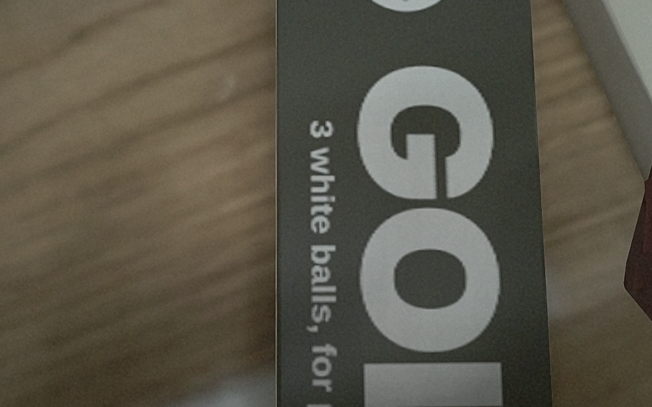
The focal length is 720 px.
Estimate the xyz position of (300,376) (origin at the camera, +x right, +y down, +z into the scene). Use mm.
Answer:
(-4, 25, 104)

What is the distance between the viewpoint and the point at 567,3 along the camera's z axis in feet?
0.520

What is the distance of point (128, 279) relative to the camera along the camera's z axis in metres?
0.143

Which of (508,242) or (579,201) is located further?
(579,201)

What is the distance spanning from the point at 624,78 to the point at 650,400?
0.066 metres

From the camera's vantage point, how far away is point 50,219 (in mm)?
144

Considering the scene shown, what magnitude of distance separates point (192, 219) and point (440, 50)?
62 millimetres

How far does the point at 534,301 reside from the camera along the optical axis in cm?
10.9

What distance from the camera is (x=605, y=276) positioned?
151 millimetres

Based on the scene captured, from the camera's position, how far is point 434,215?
0.110 m

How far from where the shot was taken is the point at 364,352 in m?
0.106

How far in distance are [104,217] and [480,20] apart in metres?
0.082

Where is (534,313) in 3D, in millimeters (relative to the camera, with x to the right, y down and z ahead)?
(31, 17, 108)

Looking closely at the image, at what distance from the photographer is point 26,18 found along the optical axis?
151 mm

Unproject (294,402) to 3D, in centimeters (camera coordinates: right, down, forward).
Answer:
(-0.5, 2.9, 10.4)

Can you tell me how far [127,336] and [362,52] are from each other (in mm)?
73

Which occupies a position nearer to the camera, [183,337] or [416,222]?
[416,222]

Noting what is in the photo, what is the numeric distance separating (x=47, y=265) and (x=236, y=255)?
0.124 feet

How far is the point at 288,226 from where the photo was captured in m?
0.108

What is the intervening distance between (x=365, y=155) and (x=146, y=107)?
0.060 meters

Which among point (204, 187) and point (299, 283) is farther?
point (204, 187)
